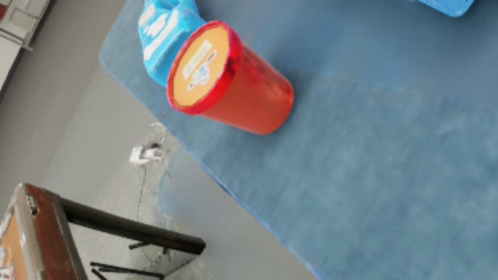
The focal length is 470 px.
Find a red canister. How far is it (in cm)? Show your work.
Pixel: (259, 88)
Edges: (236, 127), (270, 65)
Apparent size = √((270 − 236)² + (127 − 65)²) = 71 px
True size ≈ 8.5 cm
Depth = focal length × true size ÷ apparent size = 470 × 8.5 ÷ 71 = 56.3 cm
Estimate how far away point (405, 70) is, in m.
0.482
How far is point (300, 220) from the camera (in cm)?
51.5
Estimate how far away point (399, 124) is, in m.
0.467
